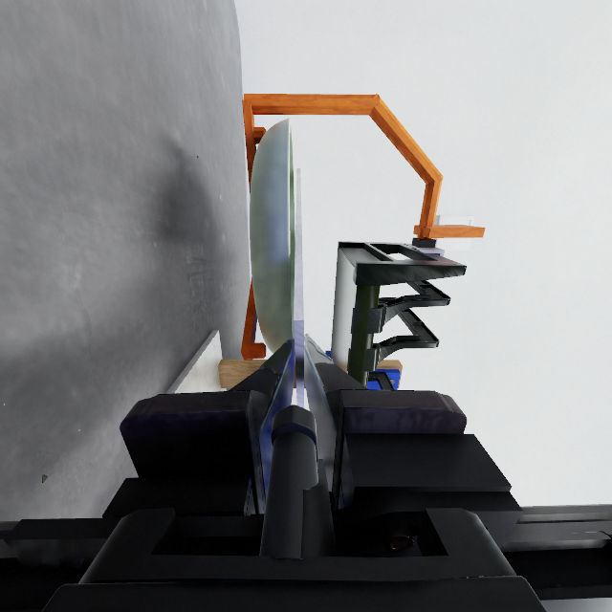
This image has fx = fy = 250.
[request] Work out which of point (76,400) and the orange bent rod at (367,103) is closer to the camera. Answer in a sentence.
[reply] In this photo, of point (76,400) and the orange bent rod at (367,103), the one closer to the camera is point (76,400).
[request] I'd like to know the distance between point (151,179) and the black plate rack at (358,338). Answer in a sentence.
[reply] The distance of point (151,179) from the black plate rack at (358,338) is about 0.219 m.
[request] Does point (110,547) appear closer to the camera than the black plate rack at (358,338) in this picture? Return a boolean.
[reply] true
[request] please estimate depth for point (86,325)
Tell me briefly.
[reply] Looking through the camera, point (86,325) is about 0.149 m away.
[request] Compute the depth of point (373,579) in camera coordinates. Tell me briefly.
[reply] Measured from the camera, point (373,579) is 0.028 m away.
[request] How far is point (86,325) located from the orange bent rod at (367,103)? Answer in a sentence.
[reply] The Euclidean distance from point (86,325) to the orange bent rod at (367,103) measures 0.236 m.
